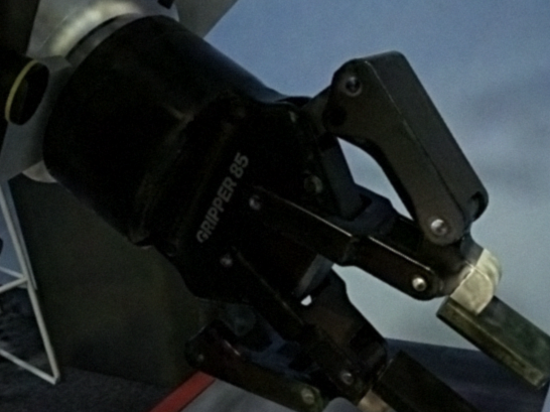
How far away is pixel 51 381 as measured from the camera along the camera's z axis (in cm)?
172.3

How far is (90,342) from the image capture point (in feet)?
5.675

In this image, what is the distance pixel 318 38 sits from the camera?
1.464m

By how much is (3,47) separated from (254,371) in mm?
140

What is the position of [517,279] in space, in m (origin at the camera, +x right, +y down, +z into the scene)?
(0.483, 0.149, 1.408)

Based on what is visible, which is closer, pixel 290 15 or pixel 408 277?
pixel 408 277

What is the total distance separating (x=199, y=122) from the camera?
223 mm

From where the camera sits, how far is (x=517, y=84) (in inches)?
51.58

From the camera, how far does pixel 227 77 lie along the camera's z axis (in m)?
0.228

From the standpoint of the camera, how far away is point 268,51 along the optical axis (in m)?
1.526

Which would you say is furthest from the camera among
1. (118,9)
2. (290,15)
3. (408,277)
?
(290,15)

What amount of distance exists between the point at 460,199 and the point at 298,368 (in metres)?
0.095

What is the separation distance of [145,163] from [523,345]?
0.414ft

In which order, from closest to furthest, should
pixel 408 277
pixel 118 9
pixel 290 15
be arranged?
pixel 408 277
pixel 118 9
pixel 290 15

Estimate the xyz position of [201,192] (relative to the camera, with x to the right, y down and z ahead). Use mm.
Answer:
(-26, -4, 239)

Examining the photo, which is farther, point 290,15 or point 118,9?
point 290,15

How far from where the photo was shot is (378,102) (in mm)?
198

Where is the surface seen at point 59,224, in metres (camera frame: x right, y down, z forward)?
(-0.524, 0.044, 1.641)

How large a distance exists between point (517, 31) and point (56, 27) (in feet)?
3.946

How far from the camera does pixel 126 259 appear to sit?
5.156ft

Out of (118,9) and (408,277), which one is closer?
(408,277)

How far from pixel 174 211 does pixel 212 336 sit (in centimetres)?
5.0
